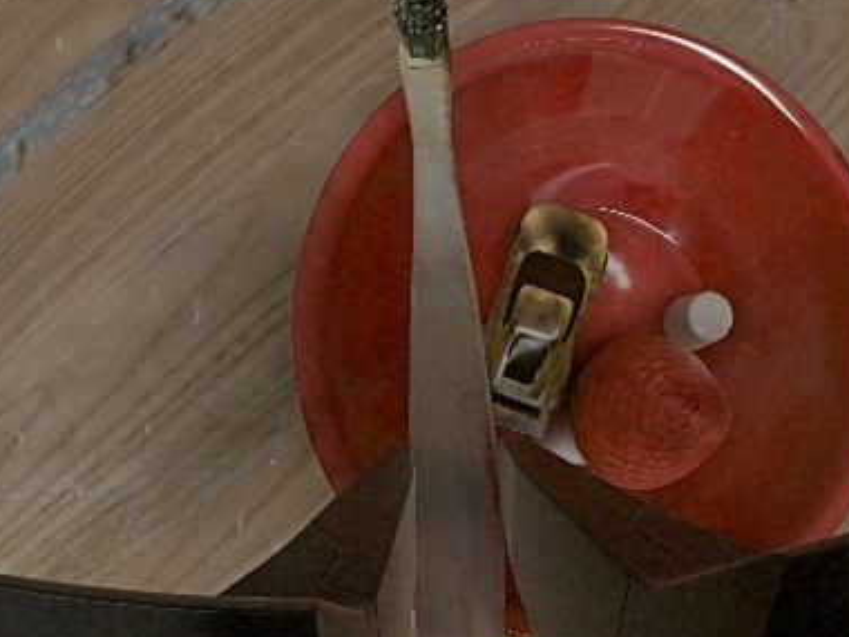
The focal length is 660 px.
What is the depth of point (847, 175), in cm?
15.1
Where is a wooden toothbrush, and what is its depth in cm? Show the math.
Position in the image: (454, 376)
Endpoints: (408, 410), (491, 406)
Size in the image = √((491 − 408)² + (410 − 406)²) = 83 px
Real size ≈ 1.4 cm
Depth = focal length × real size ÷ size in the image = 660 × 1.4 ÷ 83 = 11.1 cm
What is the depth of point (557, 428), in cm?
19.3
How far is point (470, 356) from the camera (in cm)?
11.0
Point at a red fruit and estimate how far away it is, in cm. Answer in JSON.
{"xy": [669, 412], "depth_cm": 14.6}
